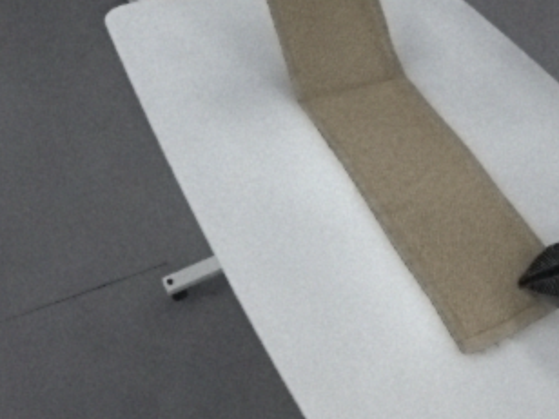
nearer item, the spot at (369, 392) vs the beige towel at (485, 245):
The spot at (369, 392).
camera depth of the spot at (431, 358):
55.8 centimetres.
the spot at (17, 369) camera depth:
132.6 centimetres.
